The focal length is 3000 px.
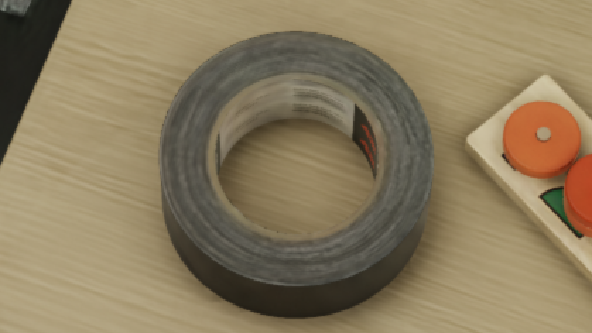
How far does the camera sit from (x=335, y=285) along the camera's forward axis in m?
1.37

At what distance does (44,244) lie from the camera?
1419 millimetres

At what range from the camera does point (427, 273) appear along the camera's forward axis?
1.42 m

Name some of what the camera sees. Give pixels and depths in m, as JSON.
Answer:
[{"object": "dark grey tape roll", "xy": [281, 61], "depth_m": 1.402}, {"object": "orange disc", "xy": [524, 131], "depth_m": 1.417}]

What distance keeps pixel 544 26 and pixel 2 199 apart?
27.7cm

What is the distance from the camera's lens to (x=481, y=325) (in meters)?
1.41

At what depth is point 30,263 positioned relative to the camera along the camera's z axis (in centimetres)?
141.6

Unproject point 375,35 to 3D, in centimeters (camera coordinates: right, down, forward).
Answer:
(3.9, -6.4, 145.9)

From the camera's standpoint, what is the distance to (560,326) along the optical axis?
1.41 metres

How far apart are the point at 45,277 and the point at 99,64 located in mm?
111

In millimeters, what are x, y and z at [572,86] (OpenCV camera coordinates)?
(134, -39, 1451)

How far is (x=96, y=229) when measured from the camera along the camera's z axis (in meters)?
1.42

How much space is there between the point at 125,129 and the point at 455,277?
174 millimetres

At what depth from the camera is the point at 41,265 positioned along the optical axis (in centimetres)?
141.5

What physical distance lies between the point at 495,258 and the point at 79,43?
228mm
